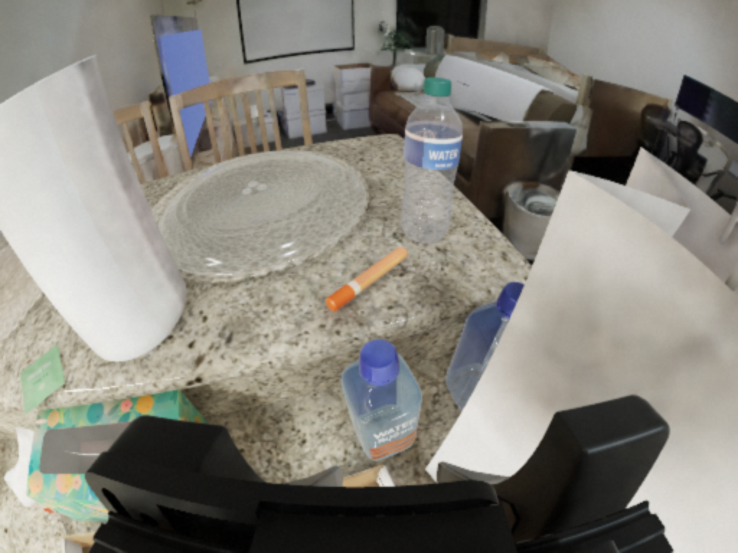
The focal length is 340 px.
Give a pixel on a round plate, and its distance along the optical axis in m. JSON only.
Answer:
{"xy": [239, 232], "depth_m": 0.403}

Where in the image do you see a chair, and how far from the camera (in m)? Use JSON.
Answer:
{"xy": [264, 79], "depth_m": 0.978}

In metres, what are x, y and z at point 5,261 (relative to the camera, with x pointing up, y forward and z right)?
(0.032, 0.427, -0.764)

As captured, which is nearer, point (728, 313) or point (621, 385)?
point (728, 313)

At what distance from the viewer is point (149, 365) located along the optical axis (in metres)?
0.30

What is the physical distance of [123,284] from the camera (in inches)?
10.13

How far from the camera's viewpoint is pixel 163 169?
3.405ft

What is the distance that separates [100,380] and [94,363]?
29 millimetres

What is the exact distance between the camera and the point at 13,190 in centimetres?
14.6

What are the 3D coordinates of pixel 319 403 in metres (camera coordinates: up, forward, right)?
(-0.156, 0.398, -0.061)

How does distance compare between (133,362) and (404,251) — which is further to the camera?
(404,251)

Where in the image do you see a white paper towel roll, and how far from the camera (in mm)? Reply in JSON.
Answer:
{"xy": [67, 196], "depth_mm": 183}

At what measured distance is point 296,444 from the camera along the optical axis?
14.14 inches

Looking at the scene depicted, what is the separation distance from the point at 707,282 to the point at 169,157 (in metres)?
1.52

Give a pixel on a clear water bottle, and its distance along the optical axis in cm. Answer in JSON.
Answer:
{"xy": [437, 134], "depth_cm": 32.6}

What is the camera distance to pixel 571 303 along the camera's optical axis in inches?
5.21

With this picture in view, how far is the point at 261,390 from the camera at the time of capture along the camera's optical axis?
0.37 meters

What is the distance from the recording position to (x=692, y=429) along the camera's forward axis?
0.08 meters

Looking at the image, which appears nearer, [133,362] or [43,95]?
[43,95]

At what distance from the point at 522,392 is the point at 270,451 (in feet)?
0.99

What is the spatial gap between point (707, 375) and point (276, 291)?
0.38m

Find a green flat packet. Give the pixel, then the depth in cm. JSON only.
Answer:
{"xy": [35, 378], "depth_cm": 26.3}
